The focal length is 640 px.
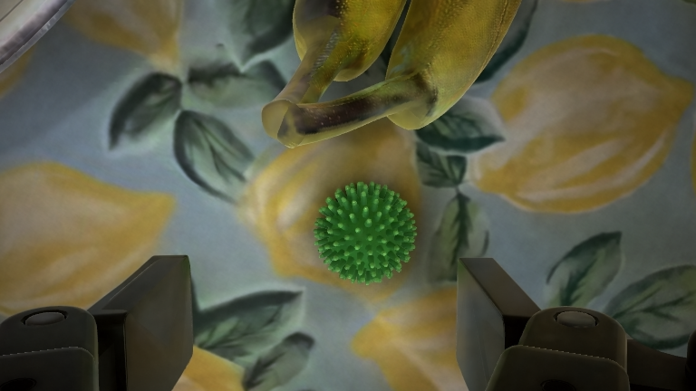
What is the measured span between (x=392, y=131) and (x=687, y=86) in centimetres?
11.5

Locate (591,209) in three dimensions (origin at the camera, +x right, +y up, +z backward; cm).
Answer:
(9.7, -0.6, -25.4)

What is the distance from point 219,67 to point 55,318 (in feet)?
0.552

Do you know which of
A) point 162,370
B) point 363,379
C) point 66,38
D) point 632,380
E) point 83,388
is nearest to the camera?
point 83,388

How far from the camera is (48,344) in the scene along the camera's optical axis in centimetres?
7.3

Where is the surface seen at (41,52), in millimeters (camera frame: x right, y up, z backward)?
(-115, 54, -239)

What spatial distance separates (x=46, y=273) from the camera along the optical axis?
0.251 meters

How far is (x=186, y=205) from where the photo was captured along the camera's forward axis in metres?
0.243

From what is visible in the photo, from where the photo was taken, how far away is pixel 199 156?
0.233 metres

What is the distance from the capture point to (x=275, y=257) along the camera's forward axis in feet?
0.825

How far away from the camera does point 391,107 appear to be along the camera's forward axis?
0.188 m

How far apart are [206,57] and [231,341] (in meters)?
0.112

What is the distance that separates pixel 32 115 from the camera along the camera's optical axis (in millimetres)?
242

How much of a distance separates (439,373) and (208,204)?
112mm

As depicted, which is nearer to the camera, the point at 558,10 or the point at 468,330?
the point at 468,330

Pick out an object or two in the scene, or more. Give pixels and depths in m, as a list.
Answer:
- bananas (359,34): 0.198 m
- green spiky ball (379,221): 0.225 m

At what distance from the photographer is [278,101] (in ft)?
0.550

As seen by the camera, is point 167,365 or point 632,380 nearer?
point 632,380
